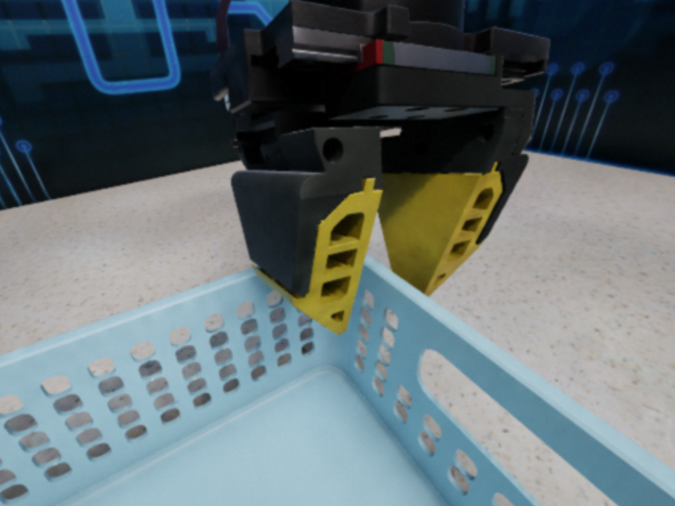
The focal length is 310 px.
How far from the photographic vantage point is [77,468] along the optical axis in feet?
0.398

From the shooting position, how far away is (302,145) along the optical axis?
0.244 feet

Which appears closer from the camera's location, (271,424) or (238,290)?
(238,290)

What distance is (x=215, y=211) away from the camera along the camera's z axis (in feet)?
1.240

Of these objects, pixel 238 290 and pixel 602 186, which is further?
pixel 602 186

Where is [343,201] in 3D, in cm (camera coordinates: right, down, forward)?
(-0.1, -1.4, 7.9)

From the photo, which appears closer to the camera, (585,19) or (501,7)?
(585,19)

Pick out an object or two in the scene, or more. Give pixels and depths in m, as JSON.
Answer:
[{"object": "light blue plastic basket", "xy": [226, 501], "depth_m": 0.134}]

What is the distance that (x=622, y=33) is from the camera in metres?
0.491

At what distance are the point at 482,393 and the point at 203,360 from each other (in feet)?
0.491

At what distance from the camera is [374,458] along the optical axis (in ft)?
0.505

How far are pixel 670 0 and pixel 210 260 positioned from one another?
2.196ft

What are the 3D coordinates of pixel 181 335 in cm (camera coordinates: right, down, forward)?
(-11.7, 5.7, 20.9)

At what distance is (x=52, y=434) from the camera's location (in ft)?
0.358

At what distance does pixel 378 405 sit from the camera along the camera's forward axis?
165mm

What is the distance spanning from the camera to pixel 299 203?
72mm

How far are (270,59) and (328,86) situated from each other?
0.059 feet

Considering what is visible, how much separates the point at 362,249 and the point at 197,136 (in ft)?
1.768
